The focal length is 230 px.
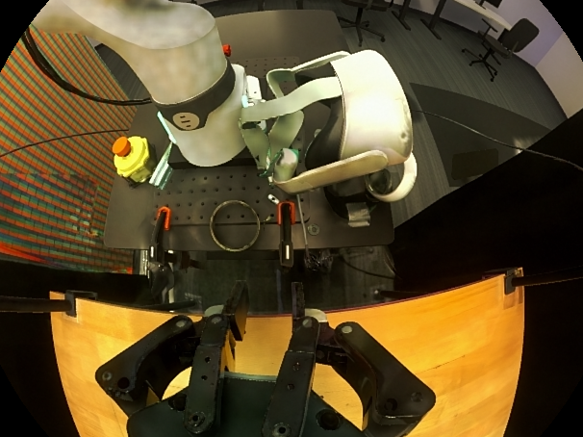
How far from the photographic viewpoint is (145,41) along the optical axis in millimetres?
134

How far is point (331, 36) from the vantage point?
551 millimetres

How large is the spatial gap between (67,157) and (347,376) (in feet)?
3.651

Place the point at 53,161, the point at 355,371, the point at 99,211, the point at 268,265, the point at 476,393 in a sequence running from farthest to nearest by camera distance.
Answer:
the point at 268,265
the point at 99,211
the point at 53,161
the point at 476,393
the point at 355,371

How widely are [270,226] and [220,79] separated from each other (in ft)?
0.806

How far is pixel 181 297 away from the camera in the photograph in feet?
3.757

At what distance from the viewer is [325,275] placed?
1.179m

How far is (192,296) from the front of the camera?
3.765ft

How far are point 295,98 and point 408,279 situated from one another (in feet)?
3.506

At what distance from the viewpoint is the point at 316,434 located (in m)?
0.048

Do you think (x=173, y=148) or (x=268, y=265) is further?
(x=268, y=265)

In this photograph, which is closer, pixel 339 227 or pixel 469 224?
pixel 339 227

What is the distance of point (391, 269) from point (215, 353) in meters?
1.230

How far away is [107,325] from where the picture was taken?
31.6 cm

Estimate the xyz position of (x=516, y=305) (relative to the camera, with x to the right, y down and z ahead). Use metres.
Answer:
(0.524, 0.204, 0.312)

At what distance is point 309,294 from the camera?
3.786 ft

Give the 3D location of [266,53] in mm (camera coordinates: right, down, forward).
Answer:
(-71, -468, 521)
